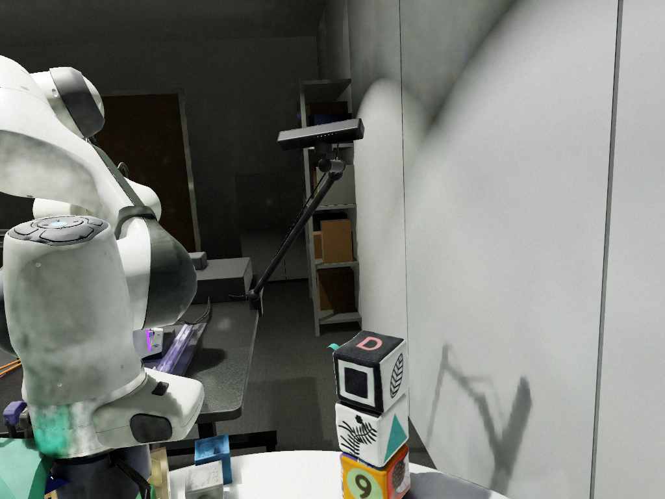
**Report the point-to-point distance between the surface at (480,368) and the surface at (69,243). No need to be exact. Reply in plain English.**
120 cm

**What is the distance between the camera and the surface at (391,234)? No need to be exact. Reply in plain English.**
The surface at (391,234) sits about 221 cm away.

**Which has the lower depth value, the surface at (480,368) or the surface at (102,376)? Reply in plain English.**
Should be the surface at (102,376).

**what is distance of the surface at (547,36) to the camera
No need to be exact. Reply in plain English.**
86 cm.

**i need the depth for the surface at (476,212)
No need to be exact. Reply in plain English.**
It's roughly 123 cm from the lens.

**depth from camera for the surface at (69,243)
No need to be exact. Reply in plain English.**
About 32 cm.

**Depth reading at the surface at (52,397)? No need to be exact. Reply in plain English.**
That's 32 cm.

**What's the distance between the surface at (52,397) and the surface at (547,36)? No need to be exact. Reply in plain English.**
Around 97 cm, point to point.

